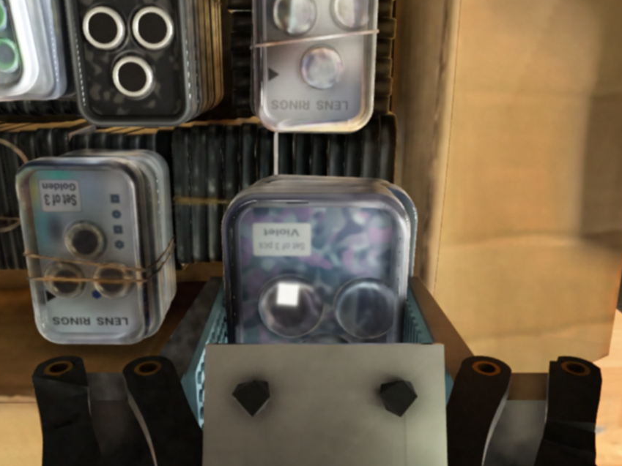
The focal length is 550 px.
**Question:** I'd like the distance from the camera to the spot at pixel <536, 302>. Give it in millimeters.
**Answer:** ~258mm

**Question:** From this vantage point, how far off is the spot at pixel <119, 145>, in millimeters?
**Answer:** ~296mm

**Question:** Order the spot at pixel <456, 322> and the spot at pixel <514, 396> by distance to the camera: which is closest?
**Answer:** The spot at pixel <514, 396>

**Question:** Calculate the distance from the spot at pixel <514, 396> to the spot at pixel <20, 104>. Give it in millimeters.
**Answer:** ~277mm

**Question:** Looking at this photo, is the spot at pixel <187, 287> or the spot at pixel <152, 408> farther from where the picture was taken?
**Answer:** The spot at pixel <187, 287>

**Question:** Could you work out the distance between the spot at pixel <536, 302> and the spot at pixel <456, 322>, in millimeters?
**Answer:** ~44mm

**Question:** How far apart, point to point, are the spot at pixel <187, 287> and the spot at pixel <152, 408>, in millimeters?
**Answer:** ~259mm

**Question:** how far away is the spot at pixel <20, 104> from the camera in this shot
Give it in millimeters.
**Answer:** ~287mm

